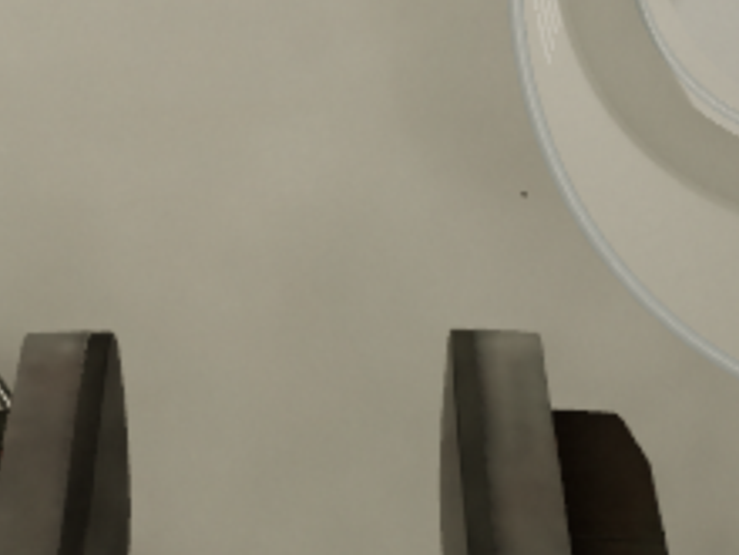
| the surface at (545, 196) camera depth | 26 cm |
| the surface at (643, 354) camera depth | 26 cm |
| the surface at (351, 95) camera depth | 25 cm |
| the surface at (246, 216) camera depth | 26 cm |
